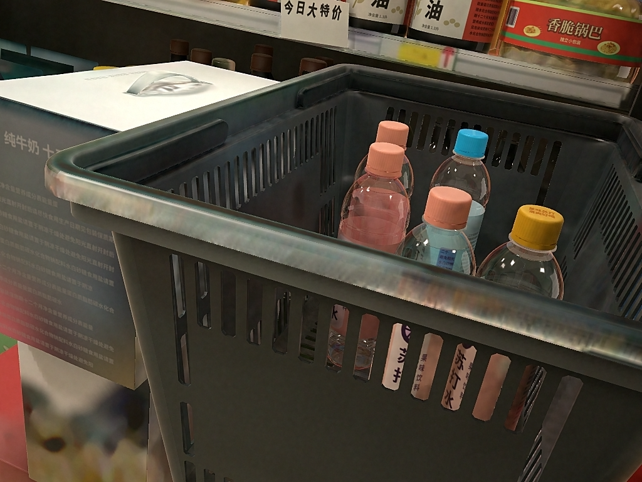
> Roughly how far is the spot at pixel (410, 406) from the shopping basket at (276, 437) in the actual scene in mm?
Close to 87 mm.
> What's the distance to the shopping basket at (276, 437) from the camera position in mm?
It's 312 mm away.
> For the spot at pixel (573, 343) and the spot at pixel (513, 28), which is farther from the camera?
My answer is the spot at pixel (513, 28).
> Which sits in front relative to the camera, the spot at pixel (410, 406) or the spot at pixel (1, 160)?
Should be the spot at pixel (410, 406).
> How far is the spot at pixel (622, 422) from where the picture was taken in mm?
It's about 226 mm away.
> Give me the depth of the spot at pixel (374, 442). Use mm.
Roughly 285 mm from the viewpoint.
